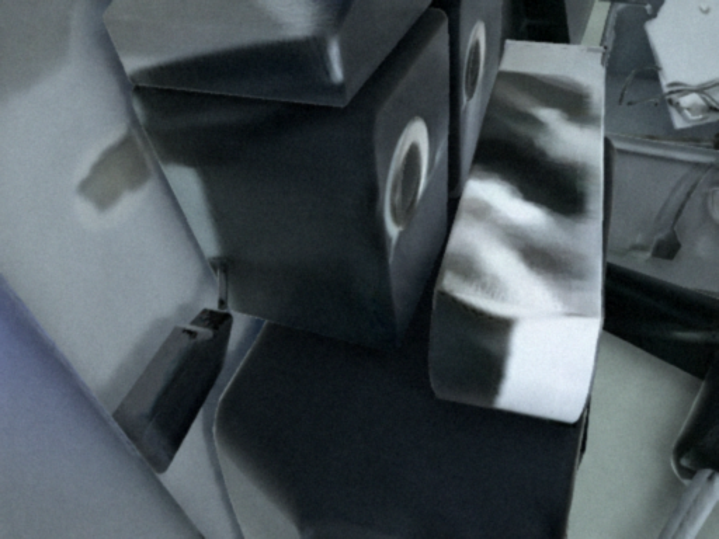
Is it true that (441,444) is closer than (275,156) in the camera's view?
No

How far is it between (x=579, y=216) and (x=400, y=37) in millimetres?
69

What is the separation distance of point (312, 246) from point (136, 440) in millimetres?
67

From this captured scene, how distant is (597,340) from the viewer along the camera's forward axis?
161 millimetres

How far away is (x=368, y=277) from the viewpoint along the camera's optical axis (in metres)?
0.189

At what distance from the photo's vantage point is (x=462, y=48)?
224mm

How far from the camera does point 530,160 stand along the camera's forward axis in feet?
0.690

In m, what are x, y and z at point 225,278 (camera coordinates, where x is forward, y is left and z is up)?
(0.203, 0.040, -0.003)

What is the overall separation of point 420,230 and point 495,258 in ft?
0.141

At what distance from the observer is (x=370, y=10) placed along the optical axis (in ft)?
0.478

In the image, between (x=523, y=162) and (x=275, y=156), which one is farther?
(x=523, y=162)

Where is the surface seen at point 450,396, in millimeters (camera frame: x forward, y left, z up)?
(192, -26, -36)

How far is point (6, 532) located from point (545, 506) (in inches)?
4.97

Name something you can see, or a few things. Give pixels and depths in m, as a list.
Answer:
- rectangular block (523, 355): 0.166 m

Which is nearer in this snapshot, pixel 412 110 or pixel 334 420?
pixel 412 110

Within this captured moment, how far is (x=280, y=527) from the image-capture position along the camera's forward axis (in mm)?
209

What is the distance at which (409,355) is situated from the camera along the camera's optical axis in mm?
218

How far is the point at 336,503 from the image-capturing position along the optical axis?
183 mm
